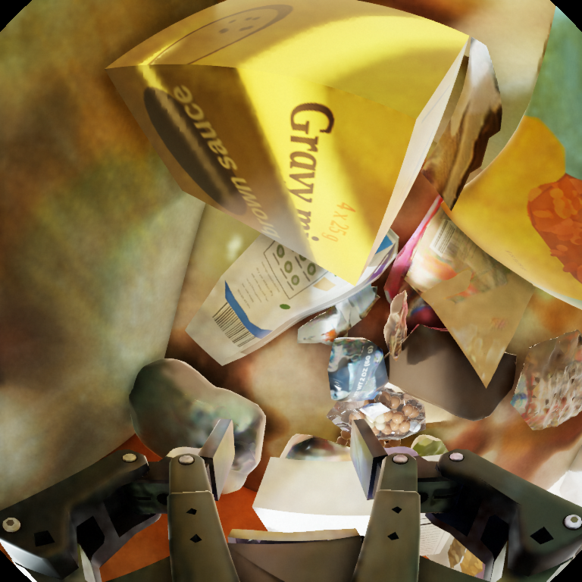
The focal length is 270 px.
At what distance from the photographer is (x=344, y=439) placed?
20.9cm

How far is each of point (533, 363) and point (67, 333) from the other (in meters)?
0.338

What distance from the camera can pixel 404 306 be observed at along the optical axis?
0.171 m

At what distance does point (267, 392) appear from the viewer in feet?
0.742

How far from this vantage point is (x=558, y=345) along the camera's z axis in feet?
0.461

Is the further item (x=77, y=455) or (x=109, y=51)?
(x=77, y=455)

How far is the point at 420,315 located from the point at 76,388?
0.868 feet

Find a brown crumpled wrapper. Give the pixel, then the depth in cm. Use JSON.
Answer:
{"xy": [392, 330], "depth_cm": 16.2}

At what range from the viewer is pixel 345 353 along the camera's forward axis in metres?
0.172

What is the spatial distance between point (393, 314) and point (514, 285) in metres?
0.113

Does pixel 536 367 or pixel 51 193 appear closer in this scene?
pixel 51 193

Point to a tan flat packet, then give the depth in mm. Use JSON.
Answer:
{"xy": [485, 319], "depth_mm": 160}

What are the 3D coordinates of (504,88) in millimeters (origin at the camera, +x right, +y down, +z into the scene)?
(115, -109, 81)

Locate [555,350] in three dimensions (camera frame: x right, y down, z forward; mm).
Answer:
(221, 50, 142)

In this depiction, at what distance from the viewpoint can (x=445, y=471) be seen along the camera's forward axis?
61 millimetres

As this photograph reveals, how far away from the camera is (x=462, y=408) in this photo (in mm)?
178

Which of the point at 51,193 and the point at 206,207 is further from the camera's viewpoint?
the point at 206,207

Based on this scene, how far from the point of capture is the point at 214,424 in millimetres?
186

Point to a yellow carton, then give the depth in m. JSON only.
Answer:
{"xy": [348, 136], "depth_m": 0.054}

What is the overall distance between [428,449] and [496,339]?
109mm

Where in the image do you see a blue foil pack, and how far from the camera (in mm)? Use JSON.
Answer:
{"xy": [364, 370], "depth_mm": 173}
